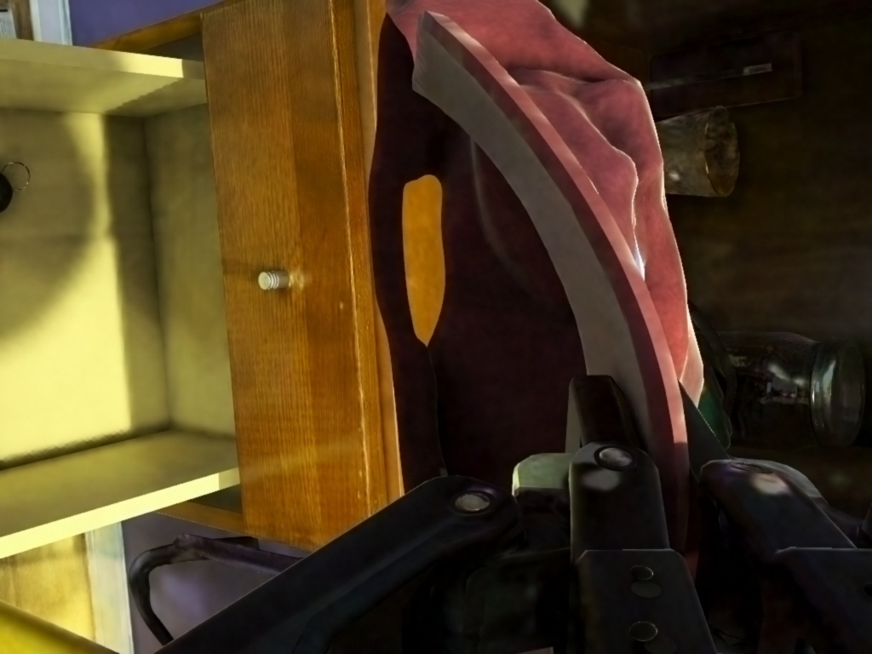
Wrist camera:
axial distance tip to the drawer seen at (315,323) - 0.37 m.
the drawer seen at (315,323) offset from gripper (L/R) - 0.12 m to the left.
